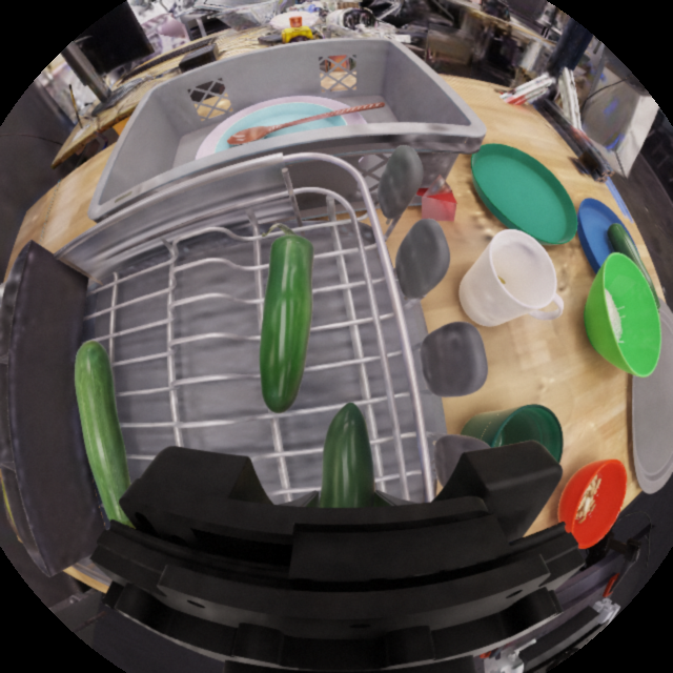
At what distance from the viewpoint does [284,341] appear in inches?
6.83

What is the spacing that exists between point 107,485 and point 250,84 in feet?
1.77

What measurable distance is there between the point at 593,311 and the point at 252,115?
535 mm

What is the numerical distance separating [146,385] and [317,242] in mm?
221

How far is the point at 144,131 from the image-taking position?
0.23m

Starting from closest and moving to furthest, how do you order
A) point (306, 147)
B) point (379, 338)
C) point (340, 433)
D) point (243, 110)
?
point (340, 433) < point (379, 338) < point (306, 147) < point (243, 110)

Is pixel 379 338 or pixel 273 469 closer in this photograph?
pixel 379 338

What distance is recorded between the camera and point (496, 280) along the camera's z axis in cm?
18.1

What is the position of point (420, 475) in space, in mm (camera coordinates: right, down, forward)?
(72, 121, 208)

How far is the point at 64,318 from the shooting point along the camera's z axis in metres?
0.18

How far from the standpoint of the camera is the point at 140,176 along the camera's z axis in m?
0.24

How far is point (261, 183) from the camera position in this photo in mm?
187

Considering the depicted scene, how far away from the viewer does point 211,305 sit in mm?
240

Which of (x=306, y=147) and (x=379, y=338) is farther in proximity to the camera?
(x=306, y=147)

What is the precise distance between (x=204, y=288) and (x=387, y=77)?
425 mm

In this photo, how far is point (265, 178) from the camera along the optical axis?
0.18 meters

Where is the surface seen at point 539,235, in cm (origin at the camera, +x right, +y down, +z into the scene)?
(27.2, -13.6, 27.7)

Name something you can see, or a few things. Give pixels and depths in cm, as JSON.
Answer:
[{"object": "large green zucchini", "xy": [102, 434], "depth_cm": 16.2}, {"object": "white mug", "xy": [519, 271], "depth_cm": 22.6}, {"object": "green bowl", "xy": [630, 301], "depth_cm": 22.4}, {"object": "green plate", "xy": [513, 180], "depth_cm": 29.7}, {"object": "small dark green vegetable", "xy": [342, 435], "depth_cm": 12.7}, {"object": "red bowl", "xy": [567, 505], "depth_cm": 17.8}]
